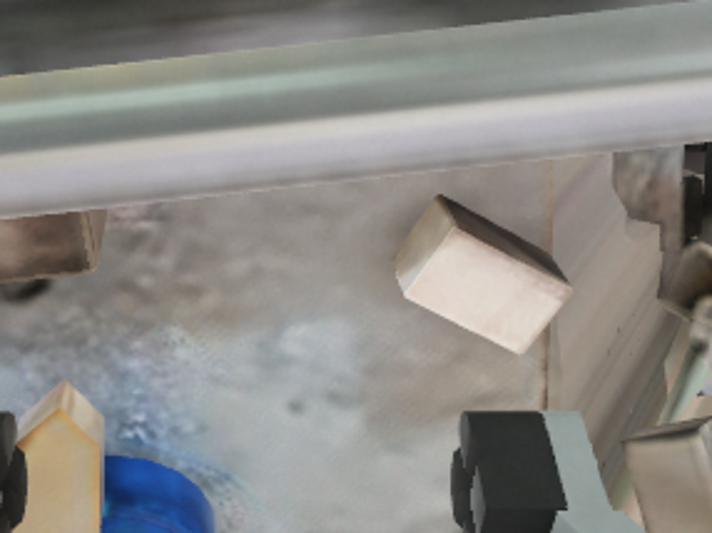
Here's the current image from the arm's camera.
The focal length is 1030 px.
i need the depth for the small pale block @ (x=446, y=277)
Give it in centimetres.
27.2 centimeters
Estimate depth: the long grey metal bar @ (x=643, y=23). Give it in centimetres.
14.7 centimeters
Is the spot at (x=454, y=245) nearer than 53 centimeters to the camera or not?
yep
